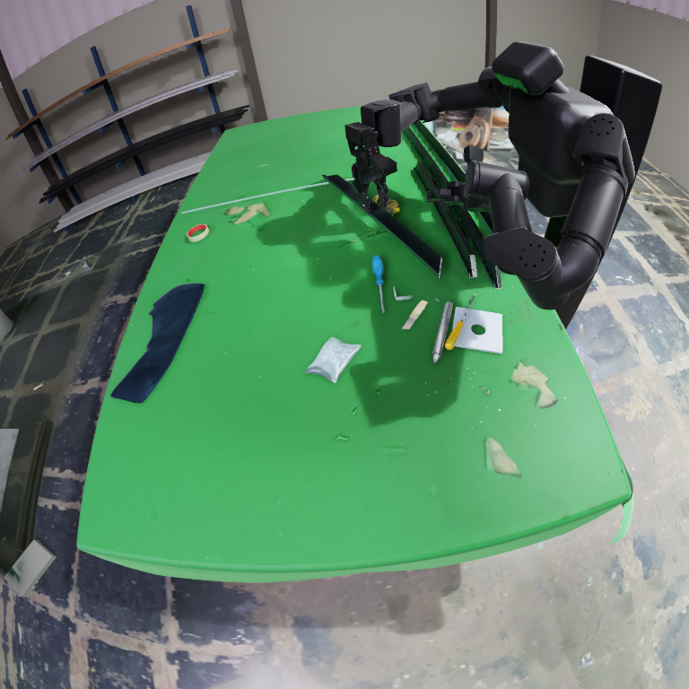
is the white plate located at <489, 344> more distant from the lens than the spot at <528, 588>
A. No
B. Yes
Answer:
A
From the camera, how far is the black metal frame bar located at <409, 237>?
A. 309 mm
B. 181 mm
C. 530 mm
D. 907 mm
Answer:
D
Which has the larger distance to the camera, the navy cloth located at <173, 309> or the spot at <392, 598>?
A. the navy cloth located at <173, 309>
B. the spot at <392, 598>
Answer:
B
